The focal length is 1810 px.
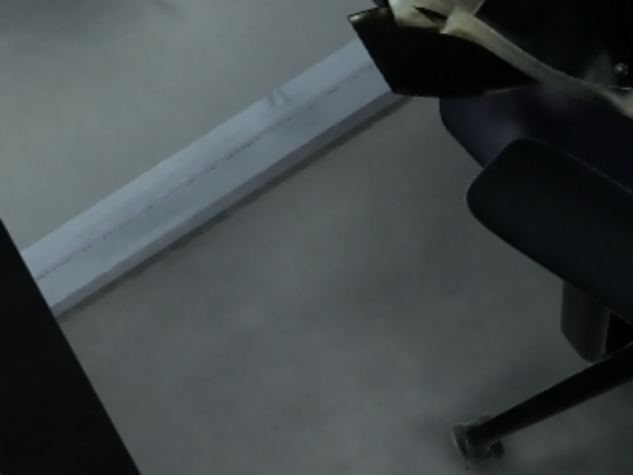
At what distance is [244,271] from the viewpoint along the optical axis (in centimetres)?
240.7

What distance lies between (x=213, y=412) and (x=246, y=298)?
0.544 ft

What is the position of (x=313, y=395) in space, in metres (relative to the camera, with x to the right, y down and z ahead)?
(-0.004, 0.200, 2.307)

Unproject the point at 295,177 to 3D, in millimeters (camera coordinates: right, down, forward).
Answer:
(-30, -80, 2468)

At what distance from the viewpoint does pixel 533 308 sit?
233.1cm

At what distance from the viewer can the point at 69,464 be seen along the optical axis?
203.0cm

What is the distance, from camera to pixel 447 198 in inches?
95.43

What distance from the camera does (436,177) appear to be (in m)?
2.441

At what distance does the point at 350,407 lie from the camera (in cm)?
229.3

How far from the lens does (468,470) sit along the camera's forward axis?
2.214m

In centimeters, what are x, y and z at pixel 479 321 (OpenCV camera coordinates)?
(20.3, 10.6, 233.1)

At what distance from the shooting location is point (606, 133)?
1.903 metres

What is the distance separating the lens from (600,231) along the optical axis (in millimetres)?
1610
